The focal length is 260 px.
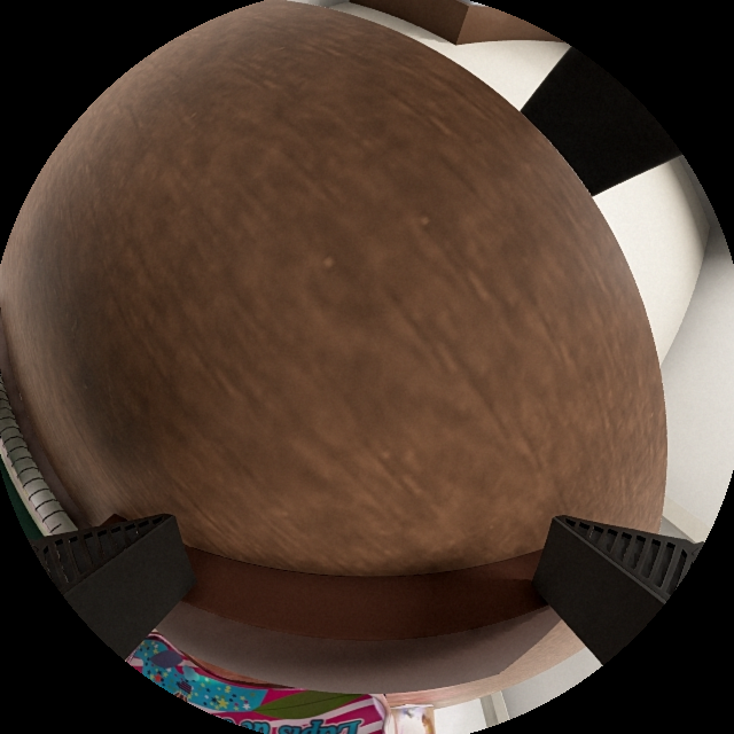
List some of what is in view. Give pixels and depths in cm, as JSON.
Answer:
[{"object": "ledger", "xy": [421, 635], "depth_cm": 4.3}]

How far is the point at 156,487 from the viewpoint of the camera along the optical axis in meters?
0.06

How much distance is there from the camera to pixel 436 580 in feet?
0.20

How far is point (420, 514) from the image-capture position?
0.06 meters

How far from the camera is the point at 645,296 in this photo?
74.7cm

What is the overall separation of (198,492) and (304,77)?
0.431 feet

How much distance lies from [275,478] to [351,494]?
20 mm

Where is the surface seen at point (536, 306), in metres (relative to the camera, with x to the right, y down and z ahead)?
(0.041, -0.015, 0.053)

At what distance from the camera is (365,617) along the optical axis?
5.0 centimetres

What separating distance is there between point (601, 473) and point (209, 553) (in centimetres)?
14.5

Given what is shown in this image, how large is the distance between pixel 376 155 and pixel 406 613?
121mm

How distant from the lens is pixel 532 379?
2.22 inches

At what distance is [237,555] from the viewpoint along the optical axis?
6.7 centimetres

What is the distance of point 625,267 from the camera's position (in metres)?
0.05

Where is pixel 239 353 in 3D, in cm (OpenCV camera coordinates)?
(-3.0, -0.3, 5.6)

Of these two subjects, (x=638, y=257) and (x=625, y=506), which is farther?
(x=638, y=257)

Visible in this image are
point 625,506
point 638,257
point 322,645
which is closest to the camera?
point 322,645

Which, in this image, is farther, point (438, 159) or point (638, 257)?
point (638, 257)
